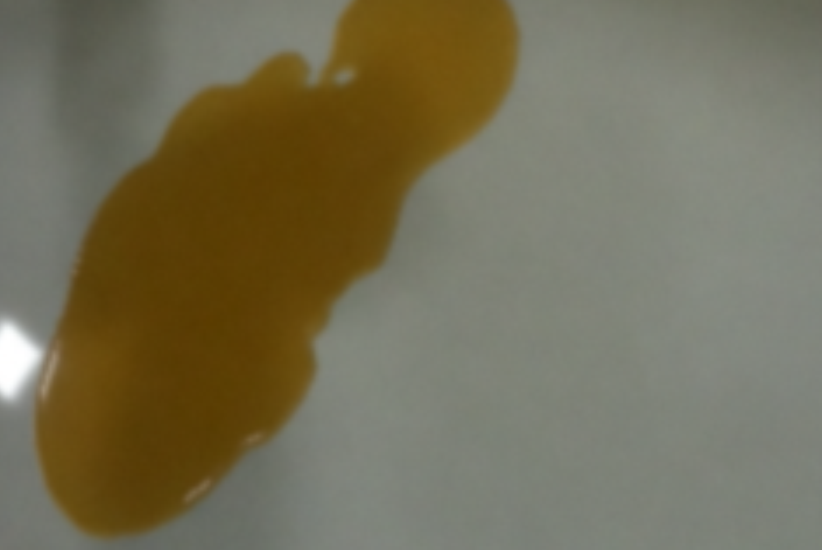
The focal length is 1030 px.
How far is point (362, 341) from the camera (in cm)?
40.8
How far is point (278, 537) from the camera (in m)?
0.374
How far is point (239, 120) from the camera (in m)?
0.484
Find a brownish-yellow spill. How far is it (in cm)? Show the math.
Location: (239, 359)
Edges: (193, 451), (266, 294)
Apparent size = sqrt((266 - 193)**2 + (451 - 294)**2) = 173 px
Physical size ~ 7.4 cm
Distance from the camera = focal length * physical size / apparent size = 1030 * 7.4 / 173 = 44.1 cm
